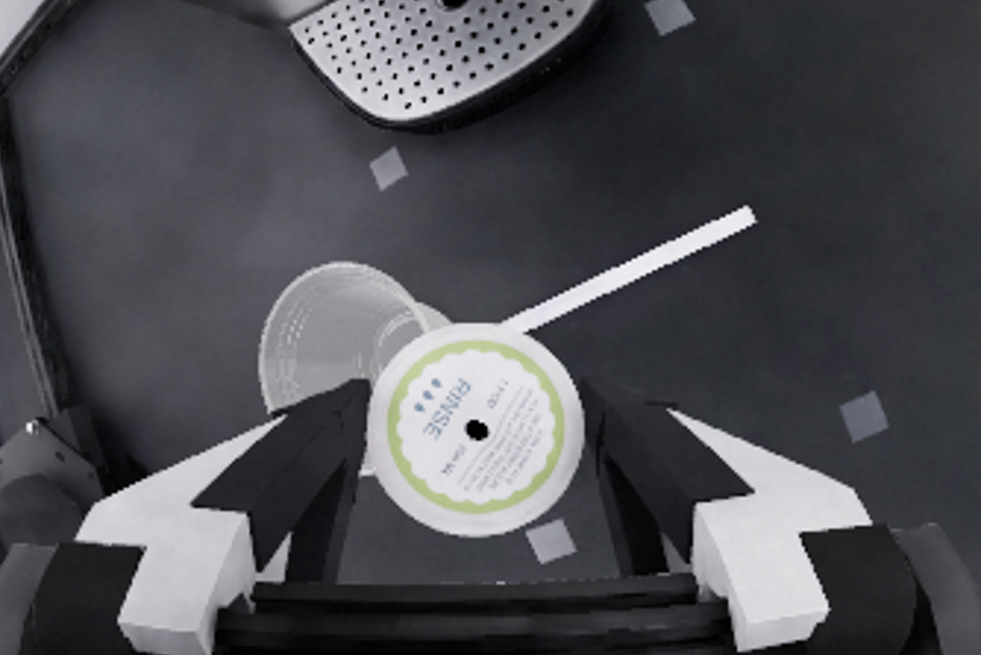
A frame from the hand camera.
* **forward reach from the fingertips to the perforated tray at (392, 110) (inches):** 8.4
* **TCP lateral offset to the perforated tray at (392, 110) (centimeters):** left: 4.1
